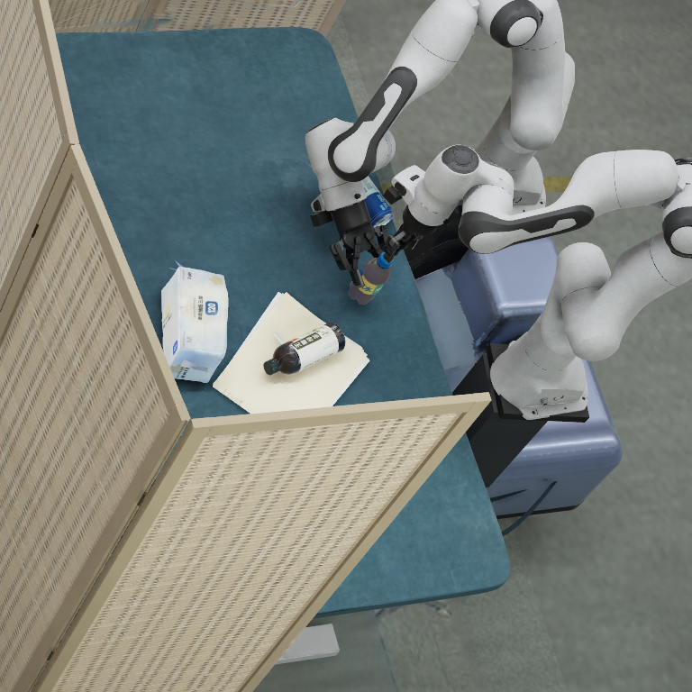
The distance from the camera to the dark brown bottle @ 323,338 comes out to 4.59m.
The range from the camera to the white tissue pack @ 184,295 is 4.48m.
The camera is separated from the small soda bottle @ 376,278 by 4.63m.
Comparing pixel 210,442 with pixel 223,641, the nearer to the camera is pixel 210,442.
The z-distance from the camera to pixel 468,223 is 4.29m.
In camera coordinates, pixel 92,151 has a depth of 4.71m.
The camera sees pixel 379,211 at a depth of 4.82m.
